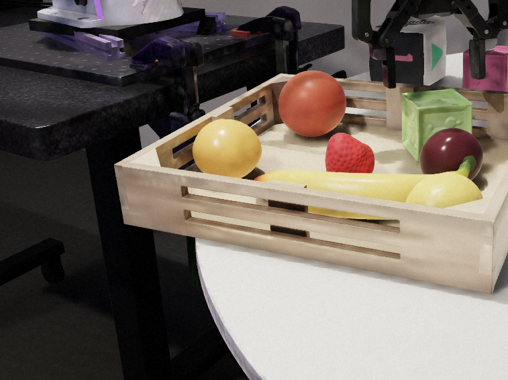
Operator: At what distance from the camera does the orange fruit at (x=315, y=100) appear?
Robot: 685 millimetres
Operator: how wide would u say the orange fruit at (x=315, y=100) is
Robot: 69 millimetres
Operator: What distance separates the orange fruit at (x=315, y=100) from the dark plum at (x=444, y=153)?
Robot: 164 millimetres
